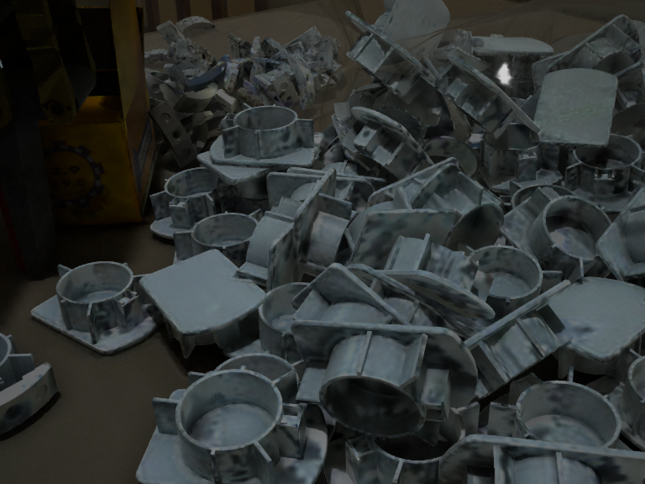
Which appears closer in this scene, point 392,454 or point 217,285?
point 392,454

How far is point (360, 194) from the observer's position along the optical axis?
0.874 ft

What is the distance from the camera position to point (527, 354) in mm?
185

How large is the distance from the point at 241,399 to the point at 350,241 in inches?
2.65

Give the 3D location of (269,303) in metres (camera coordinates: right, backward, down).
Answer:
(-0.017, -0.228, 0.019)

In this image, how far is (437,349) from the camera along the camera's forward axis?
165 mm

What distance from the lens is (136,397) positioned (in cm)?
21.5

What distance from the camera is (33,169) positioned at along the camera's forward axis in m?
0.256

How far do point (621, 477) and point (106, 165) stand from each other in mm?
213

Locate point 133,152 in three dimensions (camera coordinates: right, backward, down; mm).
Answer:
(-76, -293, -36)

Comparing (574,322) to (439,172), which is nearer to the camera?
(574,322)

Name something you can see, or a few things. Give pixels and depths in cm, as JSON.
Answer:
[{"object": "curved block", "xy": [29, 400], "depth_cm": 20.4}]

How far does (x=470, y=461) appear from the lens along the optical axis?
15.9 centimetres

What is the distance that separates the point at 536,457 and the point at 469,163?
17.4 centimetres

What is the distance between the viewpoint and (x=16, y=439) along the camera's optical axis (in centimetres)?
20.2

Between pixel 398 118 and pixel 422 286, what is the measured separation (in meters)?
0.125

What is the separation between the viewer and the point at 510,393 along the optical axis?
196 mm

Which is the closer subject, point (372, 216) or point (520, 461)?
point (520, 461)
